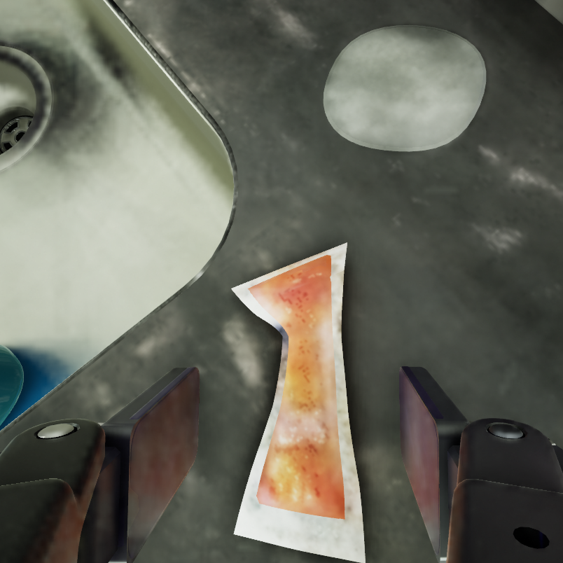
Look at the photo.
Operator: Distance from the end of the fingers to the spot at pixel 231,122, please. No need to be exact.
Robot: roughly 10 centimeters
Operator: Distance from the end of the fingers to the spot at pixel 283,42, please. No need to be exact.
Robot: roughly 13 centimeters
